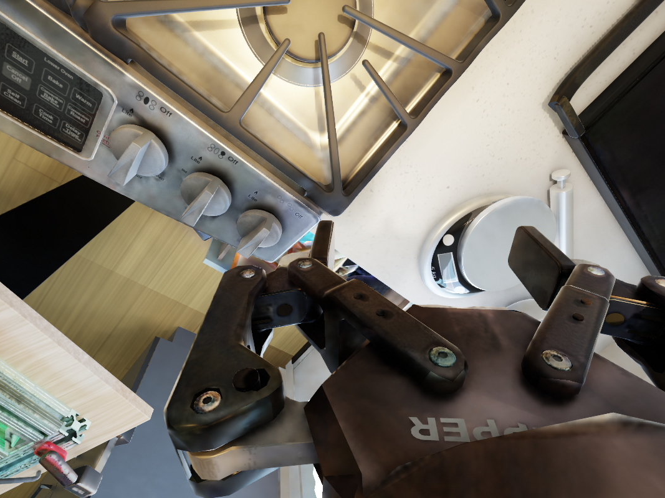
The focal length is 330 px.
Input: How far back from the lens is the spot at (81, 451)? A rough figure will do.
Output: The camera is 55 centimetres from the spot at (81, 451).
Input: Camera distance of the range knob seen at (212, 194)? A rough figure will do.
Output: Approximately 33 centimetres.
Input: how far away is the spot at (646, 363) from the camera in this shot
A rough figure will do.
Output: I'd say 10 centimetres.
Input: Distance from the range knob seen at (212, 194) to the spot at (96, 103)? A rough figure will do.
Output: My estimate is 13 centimetres.
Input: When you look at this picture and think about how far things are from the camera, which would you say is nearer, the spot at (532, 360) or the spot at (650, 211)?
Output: The spot at (532, 360) is closest.
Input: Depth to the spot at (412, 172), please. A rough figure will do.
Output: 41 centimetres or so.
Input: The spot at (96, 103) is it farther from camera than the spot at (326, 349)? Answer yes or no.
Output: Yes
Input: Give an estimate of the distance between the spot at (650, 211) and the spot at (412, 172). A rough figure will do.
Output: 39 centimetres
